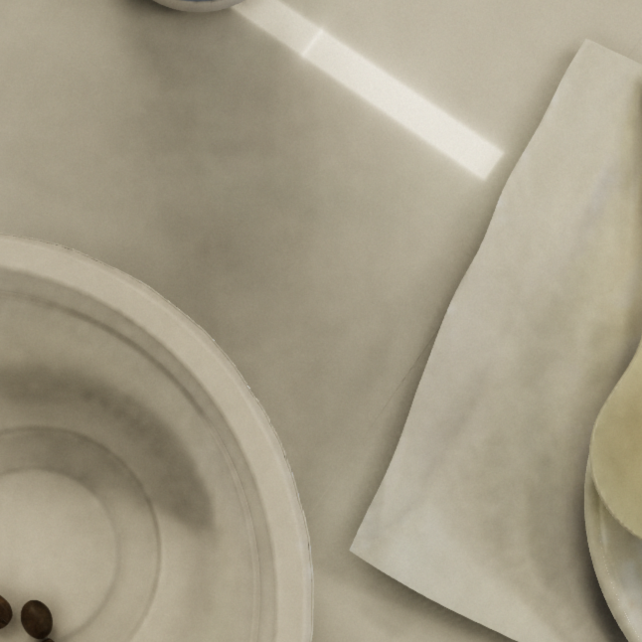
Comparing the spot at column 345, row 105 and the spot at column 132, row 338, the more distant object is the spot at column 345, row 105.
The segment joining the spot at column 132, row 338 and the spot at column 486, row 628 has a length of 13.0 centimetres.
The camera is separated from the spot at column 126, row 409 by 16.6 centimetres.
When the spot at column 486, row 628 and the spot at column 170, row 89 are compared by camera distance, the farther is the spot at column 170, row 89.
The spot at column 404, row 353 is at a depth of 18.3 centimetres.
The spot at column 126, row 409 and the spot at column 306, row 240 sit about 7.5 centimetres from each other.
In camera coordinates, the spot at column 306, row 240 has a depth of 18.8 centimetres.
